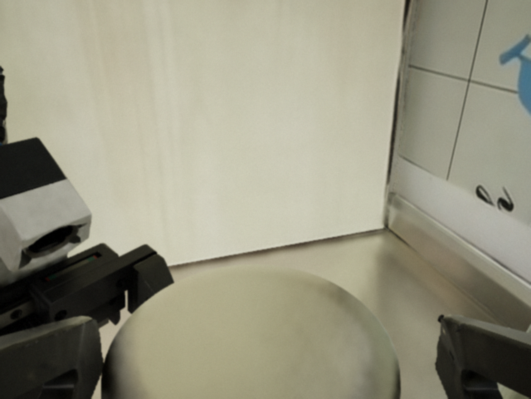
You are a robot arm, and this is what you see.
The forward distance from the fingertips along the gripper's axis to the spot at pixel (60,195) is 8.0 cm.
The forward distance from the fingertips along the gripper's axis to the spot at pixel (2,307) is 10.5 cm.
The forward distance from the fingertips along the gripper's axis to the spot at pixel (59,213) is 7.4 cm.
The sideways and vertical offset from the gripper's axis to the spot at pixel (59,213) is 8.4 cm left and 1.0 cm up.
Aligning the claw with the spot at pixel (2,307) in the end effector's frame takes 13.4 cm left and 4.8 cm down.
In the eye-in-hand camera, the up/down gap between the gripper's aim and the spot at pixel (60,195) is 1.6 cm up.
